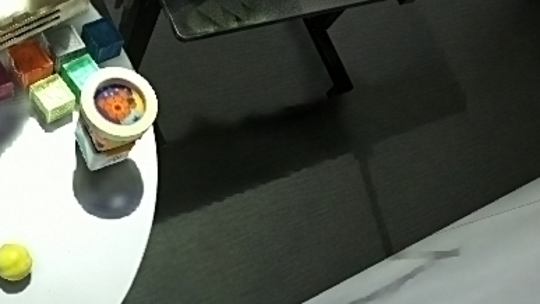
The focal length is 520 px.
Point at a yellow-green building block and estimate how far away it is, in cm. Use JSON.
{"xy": [48, 96], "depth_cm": 86.3}
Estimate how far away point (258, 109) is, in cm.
196.5
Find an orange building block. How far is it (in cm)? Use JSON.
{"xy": [31, 63], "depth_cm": 86.8}
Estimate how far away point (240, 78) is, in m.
1.973
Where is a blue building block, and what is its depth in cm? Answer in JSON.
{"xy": [98, 46], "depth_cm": 91.7}
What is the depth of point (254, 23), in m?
1.093
